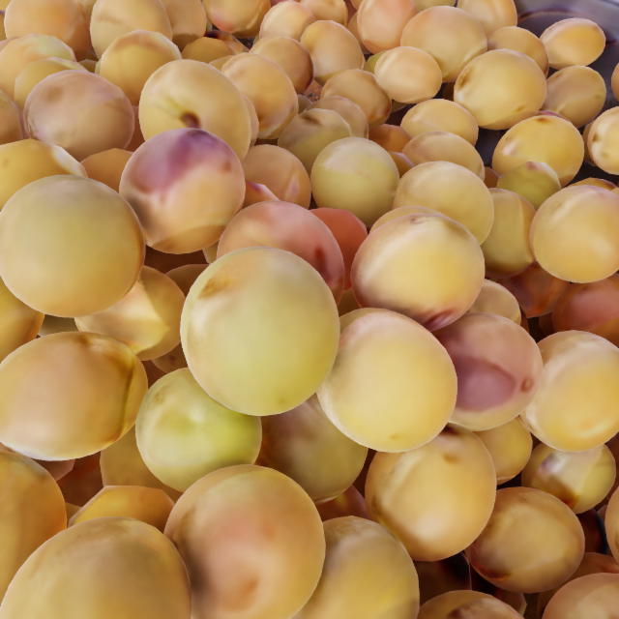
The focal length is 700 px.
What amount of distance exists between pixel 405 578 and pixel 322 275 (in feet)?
0.308

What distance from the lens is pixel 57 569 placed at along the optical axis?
0.499 ft

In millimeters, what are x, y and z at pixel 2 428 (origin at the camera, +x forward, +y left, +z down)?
(192, 84, 33)

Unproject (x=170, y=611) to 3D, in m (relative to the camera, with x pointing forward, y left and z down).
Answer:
(0.157, 0.031, 0.068)

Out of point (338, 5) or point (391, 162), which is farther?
point (338, 5)

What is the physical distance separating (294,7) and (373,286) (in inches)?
11.31

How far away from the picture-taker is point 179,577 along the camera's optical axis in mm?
164

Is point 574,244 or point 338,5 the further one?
point 338,5

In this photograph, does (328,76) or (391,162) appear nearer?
(391,162)

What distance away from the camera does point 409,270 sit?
0.214 meters

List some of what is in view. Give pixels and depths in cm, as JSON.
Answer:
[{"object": "apricot", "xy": [269, 344], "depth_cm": 17.7}]

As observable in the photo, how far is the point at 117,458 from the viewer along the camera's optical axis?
235 mm

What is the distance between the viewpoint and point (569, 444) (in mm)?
246

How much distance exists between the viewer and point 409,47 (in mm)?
401

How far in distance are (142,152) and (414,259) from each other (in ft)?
0.299

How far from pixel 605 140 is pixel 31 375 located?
1.052 ft

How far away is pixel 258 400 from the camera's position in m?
0.185

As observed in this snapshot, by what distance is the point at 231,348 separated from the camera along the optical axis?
17.7 cm
